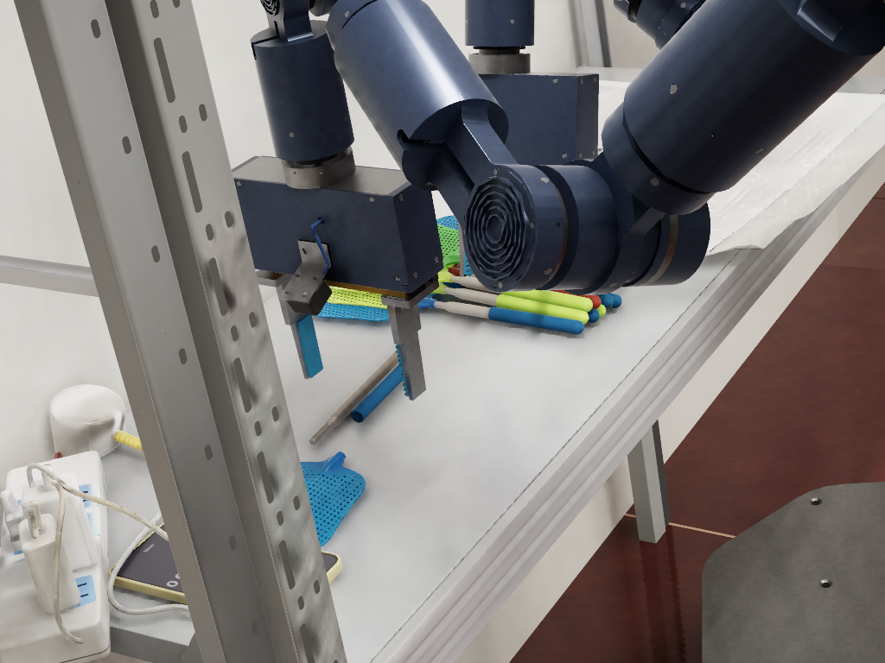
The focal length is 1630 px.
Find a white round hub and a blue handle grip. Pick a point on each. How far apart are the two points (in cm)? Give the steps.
White round hub: pixel (92, 413), depth ≈ 132.1 cm
Blue handle grip: pixel (393, 381), depth ≈ 134.9 cm
Offset in the image plane ≈ 24.4 cm
Depth offset = 134.9 − 132.1 = 2.8 cm
Total distance = √(offset in the image plane² + depth offset²) = √(24.4² + 2.8²) = 24.6 cm
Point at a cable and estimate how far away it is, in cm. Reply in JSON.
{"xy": [113, 576], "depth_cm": 115.0}
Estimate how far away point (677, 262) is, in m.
0.985
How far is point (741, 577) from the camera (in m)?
1.580
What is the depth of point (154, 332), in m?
0.834
